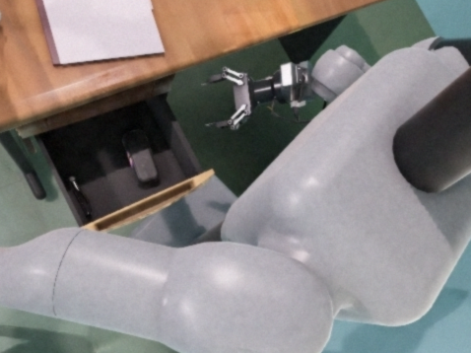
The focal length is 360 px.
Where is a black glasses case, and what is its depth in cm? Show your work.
Position in the image: (133, 146)
Edges: (131, 131), (150, 183)
Span in pixels = sqrt((150 - 131)**2 + (183 - 131)**2) = 55 px
Physical span ~ 15.0 cm
Depth = focal length * physical span / span in pixels = 360 * 15.0 / 55 = 98.2 cm
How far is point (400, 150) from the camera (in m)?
0.33
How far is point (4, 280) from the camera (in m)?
0.33
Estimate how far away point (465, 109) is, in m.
0.27
